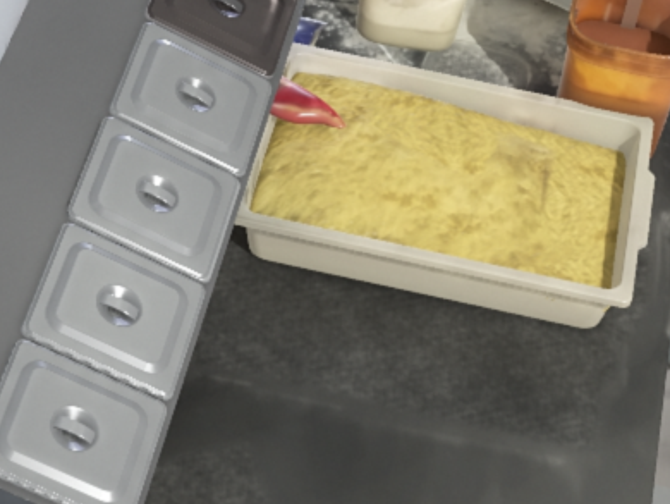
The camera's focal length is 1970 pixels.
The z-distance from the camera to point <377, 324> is 2.49 m.
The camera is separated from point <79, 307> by 2.06 m.
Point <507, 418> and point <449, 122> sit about 0.43 m from each other.
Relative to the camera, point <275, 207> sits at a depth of 2.48 m.
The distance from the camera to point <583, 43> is 2.56 m.
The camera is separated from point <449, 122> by 2.62 m.
